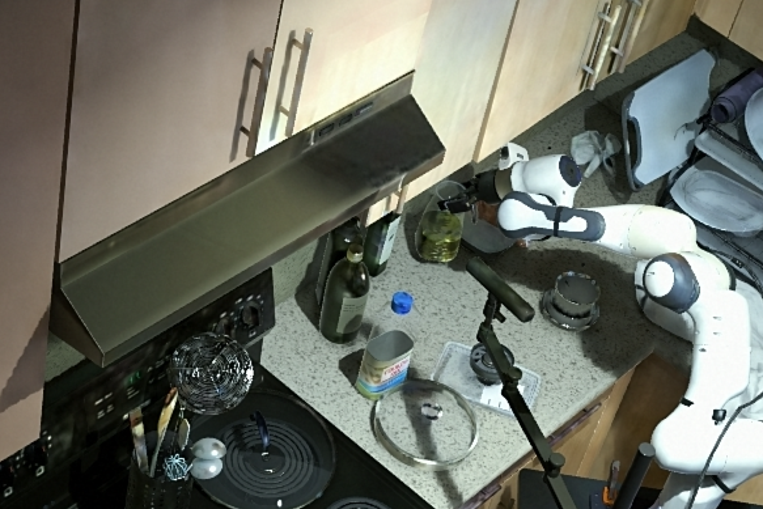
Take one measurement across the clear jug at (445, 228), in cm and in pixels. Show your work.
Physical size ≈ 9.7 cm
Endpoints: (421, 219), (461, 234)
Size in pixels = √((461 − 421)² + (234 − 219)²) = 43 px
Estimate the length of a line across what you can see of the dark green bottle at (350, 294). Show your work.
Physical size ≈ 9.3 cm
Endpoints: (324, 289), (367, 298)
Size in pixels = √((367 − 324)² + (298 − 289)²) = 44 px
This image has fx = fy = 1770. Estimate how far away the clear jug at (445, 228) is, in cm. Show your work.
Distance = focal length × physical size / size in pixels = 1770 × 9.7 / 43 = 399.3 cm
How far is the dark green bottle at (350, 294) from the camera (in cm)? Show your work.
Distance = focal length × physical size / size in pixels = 1770 × 9.3 / 44 = 374.1 cm
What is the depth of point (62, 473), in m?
3.309
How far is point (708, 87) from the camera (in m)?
4.254
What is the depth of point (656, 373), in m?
4.072
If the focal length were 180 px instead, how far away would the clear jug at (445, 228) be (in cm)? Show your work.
Distance = focal length × physical size / size in pixels = 180 × 9.7 / 43 = 40.6 cm
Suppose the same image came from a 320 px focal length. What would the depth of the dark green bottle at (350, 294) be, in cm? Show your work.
Distance = focal length × physical size / size in pixels = 320 × 9.3 / 44 = 67.6 cm
